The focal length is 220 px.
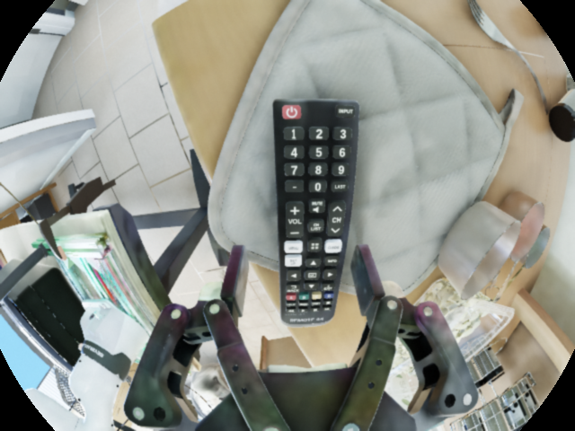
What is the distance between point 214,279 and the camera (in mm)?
1338

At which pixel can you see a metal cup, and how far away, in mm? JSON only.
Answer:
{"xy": [484, 251], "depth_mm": 108}

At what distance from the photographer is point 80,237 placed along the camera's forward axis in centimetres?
30.9

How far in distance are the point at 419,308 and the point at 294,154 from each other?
94 mm

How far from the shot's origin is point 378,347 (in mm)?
66

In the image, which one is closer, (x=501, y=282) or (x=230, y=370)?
(x=230, y=370)

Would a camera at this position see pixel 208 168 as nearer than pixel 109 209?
Yes

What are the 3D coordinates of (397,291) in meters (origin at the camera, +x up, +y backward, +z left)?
(-0.038, -0.097, -0.056)

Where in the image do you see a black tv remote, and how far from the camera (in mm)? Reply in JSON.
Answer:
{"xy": [321, 207], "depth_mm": 114}

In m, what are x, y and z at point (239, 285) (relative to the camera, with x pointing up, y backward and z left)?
(-0.036, -0.105, 0.024)

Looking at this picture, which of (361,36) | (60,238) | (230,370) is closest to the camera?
(230,370)

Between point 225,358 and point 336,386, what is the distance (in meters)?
0.04

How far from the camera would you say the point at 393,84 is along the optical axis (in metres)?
0.11

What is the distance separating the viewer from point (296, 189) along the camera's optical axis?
10.9 cm

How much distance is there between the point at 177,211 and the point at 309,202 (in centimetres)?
101.7

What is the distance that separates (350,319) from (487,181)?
192 mm

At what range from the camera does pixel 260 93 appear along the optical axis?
0.366ft

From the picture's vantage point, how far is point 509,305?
0.24 m

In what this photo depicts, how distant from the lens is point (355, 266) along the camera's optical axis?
0.12m
